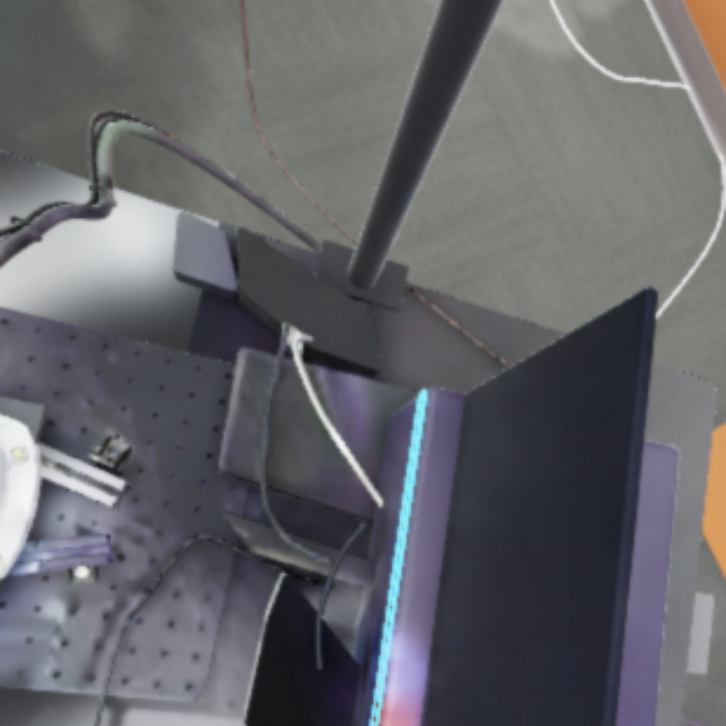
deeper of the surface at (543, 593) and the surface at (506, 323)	the surface at (506, 323)
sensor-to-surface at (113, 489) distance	55 centimetres
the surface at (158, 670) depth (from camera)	53 centimetres
